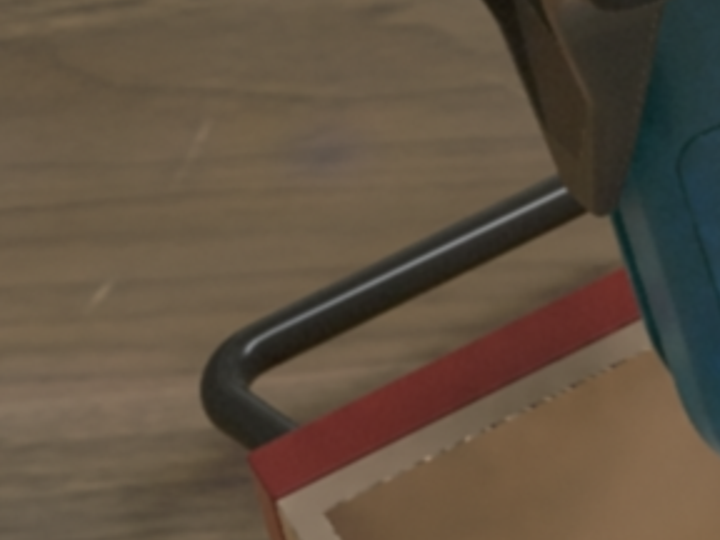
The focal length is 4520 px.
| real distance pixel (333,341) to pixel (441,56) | 63 mm |
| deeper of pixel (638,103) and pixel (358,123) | pixel (358,123) |
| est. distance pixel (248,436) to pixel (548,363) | 77 mm |
